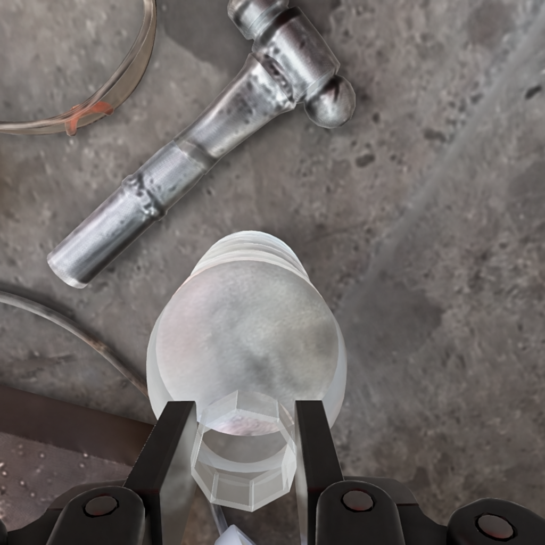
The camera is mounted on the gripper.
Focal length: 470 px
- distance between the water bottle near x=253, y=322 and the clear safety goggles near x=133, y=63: 8.6 inches
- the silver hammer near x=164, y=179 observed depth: 11.5 inches
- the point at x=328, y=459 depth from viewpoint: 3.4 inches
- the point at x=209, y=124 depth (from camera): 11.4 inches
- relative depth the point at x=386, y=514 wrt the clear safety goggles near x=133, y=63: -8.5 inches
